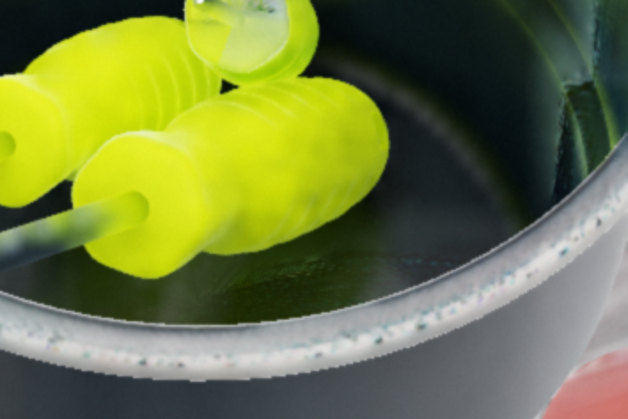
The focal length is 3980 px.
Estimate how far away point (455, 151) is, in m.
0.738
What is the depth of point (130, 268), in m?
0.646
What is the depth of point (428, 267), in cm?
72.4
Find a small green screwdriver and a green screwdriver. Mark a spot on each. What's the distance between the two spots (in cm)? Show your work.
Small green screwdriver: pixel (258, 32), depth ~ 66.7 cm
Green screwdriver: pixel (258, 157), depth ~ 66.7 cm
Difference across the image ~ 2.1 cm
Depth difference = 66.7 - 66.7 = 0.0 cm
Distance = sqrt(difference across the image**2 + depth difference**2) = sqrt(2.1**2 + 0.0**2) = 2.1 cm
